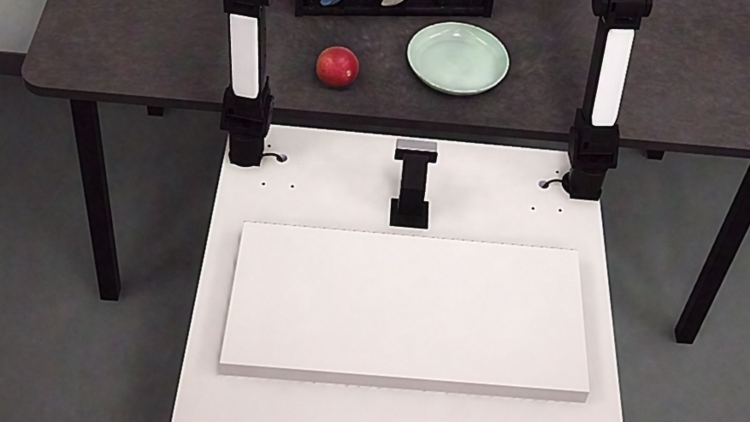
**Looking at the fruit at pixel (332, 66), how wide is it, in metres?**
roughly 0.08 m

